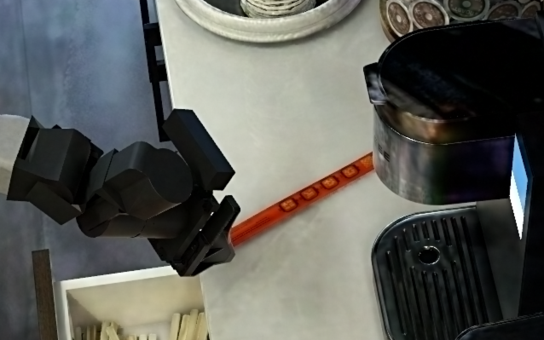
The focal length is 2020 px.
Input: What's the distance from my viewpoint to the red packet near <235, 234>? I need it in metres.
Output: 2.19 m
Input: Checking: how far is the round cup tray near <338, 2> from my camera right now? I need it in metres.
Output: 2.38 m
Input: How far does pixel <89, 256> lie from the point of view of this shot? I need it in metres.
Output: 3.28 m
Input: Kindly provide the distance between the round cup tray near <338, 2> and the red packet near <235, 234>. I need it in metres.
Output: 0.35 m
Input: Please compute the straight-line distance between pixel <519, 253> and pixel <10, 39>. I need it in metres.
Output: 1.84 m
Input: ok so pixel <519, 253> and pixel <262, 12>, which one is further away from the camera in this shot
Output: pixel <262, 12>
